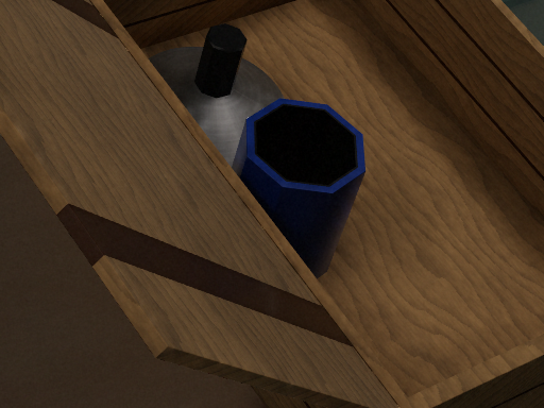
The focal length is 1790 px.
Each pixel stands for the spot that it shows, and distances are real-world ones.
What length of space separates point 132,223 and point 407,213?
0.213 m

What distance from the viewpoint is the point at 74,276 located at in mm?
584

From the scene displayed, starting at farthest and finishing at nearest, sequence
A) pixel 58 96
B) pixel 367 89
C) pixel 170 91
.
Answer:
pixel 367 89 → pixel 170 91 → pixel 58 96

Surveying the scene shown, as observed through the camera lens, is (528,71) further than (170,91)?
Yes

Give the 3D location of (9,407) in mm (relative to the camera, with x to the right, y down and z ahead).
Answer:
(-80, 62, 546)

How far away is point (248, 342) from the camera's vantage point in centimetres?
42.9

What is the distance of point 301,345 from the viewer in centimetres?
46.6

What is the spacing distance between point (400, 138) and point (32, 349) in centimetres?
16.3

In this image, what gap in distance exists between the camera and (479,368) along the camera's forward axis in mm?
515

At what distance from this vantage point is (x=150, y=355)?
570 mm

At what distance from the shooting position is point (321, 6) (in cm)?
68.3

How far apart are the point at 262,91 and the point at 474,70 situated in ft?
0.254

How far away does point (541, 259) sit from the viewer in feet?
2.043

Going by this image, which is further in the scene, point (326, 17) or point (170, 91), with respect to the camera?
point (326, 17)

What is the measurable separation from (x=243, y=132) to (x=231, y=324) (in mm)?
145

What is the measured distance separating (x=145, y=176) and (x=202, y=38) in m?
0.197

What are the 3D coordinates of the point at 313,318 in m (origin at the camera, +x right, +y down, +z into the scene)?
(0.012, 0.032, 0.499)

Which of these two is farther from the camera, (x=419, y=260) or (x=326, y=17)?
(x=326, y=17)

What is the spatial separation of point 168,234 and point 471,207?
21.0cm

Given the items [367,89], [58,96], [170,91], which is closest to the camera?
[58,96]

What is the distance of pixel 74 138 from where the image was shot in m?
0.442

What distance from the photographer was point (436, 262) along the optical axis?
61.1cm

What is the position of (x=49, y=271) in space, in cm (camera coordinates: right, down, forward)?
(-7.2, 2.2, 58.3)
